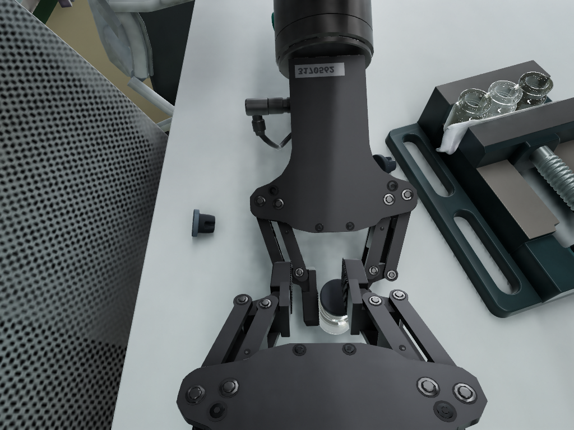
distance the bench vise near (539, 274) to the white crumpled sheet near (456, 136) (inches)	3.8
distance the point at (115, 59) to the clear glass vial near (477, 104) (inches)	35.4
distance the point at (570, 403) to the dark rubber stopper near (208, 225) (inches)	8.9
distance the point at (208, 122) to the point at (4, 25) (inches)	5.5
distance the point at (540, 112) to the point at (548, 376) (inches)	6.3
